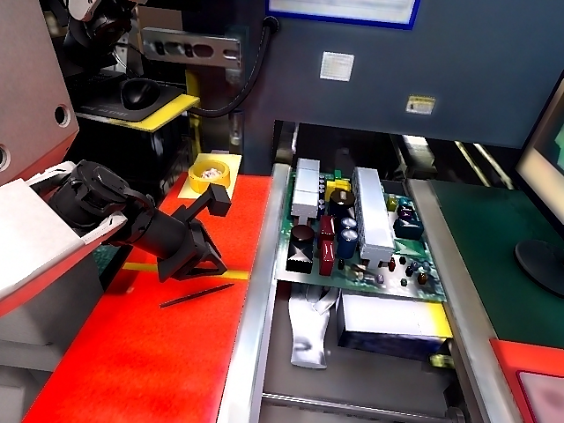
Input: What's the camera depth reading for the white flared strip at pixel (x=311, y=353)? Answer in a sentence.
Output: From where the picture was taken, the white flared strip at pixel (x=311, y=353) is about 598mm away.
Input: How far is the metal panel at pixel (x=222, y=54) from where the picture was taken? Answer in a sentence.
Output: The metal panel at pixel (x=222, y=54) lies at roughly 761mm from the camera.
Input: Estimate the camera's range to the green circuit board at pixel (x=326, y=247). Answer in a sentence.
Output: In camera coordinates, the green circuit board at pixel (x=326, y=247) has a depth of 631mm.
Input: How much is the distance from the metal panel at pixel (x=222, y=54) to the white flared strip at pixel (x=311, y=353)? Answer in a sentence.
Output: The actual distance between the metal panel at pixel (x=222, y=54) and the white flared strip at pixel (x=311, y=353) is close to 669mm.
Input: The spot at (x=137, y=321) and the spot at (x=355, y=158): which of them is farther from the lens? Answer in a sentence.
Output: For the spot at (x=137, y=321) versus the spot at (x=355, y=158), the deeper object is the spot at (x=355, y=158).
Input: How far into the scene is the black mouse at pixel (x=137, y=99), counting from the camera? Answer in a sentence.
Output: Seen from the camera, the black mouse at pixel (x=137, y=99) lies at a depth of 599mm.
